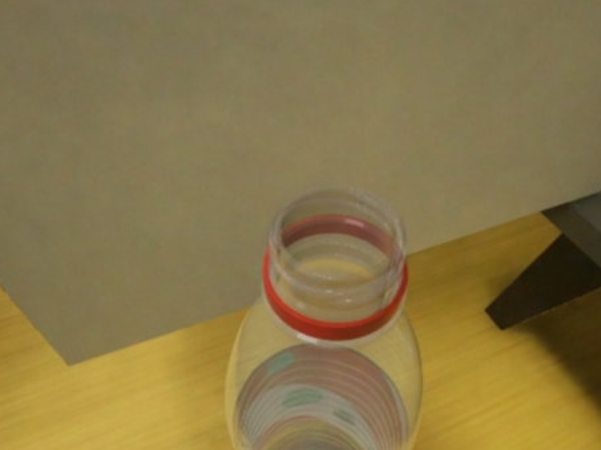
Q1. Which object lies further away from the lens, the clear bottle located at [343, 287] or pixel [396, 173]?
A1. pixel [396, 173]

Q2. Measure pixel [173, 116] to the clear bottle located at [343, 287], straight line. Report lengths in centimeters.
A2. about 6.6cm

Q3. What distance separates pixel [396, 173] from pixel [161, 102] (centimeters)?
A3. about 8.6cm

